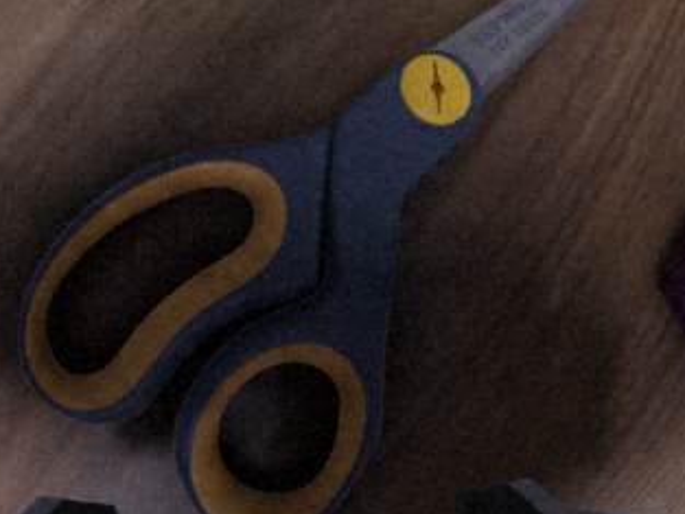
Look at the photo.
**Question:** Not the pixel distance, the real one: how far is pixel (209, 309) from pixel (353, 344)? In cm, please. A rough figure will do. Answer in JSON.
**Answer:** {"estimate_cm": 3}

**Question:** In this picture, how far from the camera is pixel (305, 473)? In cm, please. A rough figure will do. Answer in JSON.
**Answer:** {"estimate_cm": 11}

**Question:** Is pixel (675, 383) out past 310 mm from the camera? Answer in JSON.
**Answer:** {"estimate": false}

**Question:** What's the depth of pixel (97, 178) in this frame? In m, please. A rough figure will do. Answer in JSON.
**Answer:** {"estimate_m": 0.10}

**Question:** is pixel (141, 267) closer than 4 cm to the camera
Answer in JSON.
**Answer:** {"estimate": false}

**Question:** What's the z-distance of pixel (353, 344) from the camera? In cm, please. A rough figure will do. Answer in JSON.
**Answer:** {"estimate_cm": 10}

